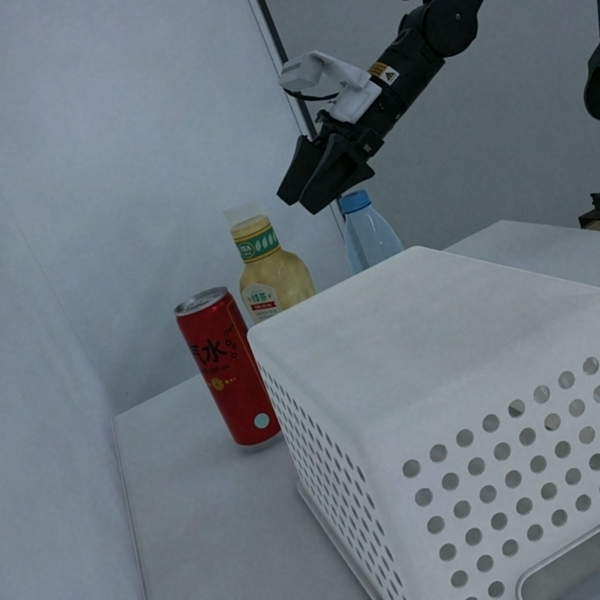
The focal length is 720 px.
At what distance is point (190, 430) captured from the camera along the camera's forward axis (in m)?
0.779

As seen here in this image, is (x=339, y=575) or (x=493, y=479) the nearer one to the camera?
(x=493, y=479)

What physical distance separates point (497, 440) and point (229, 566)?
26.4 centimetres

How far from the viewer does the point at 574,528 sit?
36.1cm

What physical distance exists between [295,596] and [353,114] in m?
0.446

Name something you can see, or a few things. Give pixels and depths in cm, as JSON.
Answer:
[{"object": "white basket", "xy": [480, 326], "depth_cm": 38.2}]

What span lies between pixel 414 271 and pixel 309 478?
0.167 meters

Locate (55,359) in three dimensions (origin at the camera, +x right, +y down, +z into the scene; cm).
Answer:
(-23.2, 5.7, 68.6)

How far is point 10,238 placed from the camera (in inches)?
31.78

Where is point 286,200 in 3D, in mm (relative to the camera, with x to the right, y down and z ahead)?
(-15, -107, 773)

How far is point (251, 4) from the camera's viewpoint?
101.0 centimetres

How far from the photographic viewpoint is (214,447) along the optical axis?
71.6 cm

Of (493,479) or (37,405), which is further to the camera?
(37,405)

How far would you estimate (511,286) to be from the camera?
0.413 metres

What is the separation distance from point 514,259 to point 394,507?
59.3cm

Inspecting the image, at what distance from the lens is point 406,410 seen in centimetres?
33.2

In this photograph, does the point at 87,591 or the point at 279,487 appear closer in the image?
the point at 87,591

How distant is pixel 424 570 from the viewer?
0.342 m
